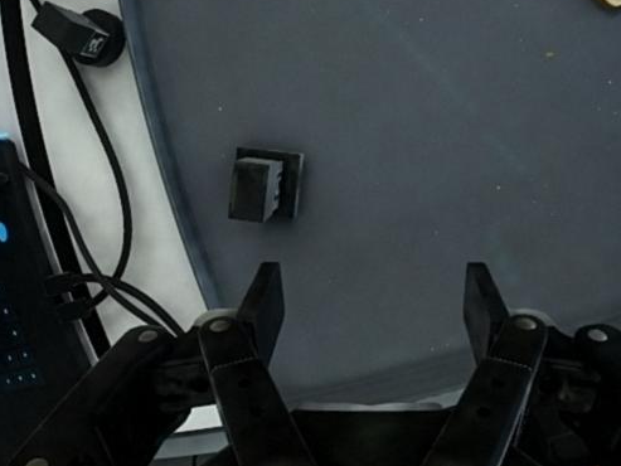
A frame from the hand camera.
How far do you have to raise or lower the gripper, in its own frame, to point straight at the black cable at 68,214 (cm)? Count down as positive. 1.9
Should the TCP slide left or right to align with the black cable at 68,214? left
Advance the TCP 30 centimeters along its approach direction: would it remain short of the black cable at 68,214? No.
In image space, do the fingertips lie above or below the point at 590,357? Above.
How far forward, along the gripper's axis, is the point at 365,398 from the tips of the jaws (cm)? 11.3
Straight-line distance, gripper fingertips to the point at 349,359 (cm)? 19.0
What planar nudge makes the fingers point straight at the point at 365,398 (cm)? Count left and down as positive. [0.8, 15.8]
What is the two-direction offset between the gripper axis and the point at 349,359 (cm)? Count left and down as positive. [2.0, 13.5]
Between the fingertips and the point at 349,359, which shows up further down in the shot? The point at 349,359.
